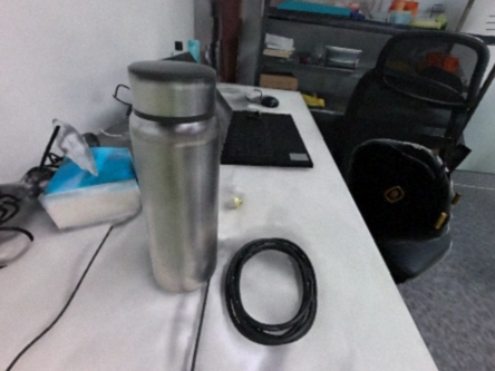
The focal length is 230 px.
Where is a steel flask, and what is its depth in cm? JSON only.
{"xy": [180, 119], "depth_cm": 18.1}
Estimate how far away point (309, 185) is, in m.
0.51
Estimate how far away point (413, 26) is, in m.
1.35
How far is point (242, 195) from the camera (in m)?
0.46
